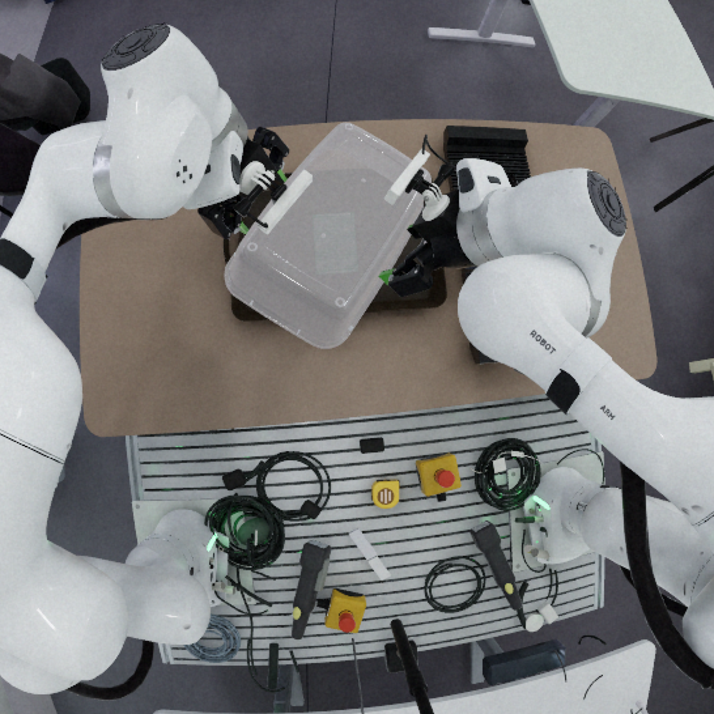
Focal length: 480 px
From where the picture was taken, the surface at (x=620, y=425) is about 329 millimetres away.
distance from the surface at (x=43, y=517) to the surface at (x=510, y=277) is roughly 405 millimetres
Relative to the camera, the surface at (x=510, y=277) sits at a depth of 378 millimetres.
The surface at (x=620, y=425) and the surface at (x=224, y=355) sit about 690 millimetres from each other.
